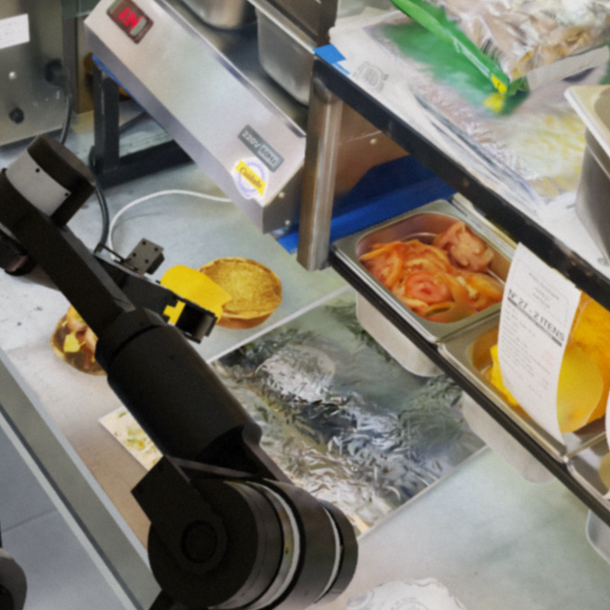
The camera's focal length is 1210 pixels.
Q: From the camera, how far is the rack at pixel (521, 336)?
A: 3.5ft.
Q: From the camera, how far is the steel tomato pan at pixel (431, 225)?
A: 4.7ft.
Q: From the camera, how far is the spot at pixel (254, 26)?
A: 4.9ft.
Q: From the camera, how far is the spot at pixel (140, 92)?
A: 4.9ft.
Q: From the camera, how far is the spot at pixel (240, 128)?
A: 4.5ft.
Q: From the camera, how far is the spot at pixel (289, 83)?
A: 4.5ft.
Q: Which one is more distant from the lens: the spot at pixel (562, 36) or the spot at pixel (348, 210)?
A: The spot at pixel (348, 210).
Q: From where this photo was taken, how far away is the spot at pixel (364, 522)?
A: 4.4ft.
